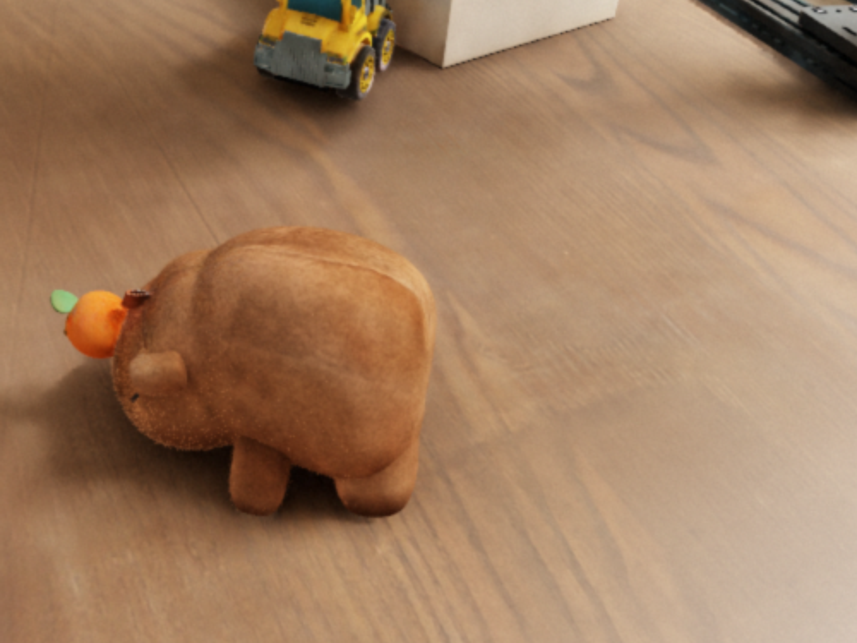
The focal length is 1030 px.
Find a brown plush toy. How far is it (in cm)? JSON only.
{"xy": [345, 309], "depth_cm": 33.3}
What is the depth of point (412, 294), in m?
0.354
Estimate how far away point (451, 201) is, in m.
0.535
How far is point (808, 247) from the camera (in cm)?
56.0
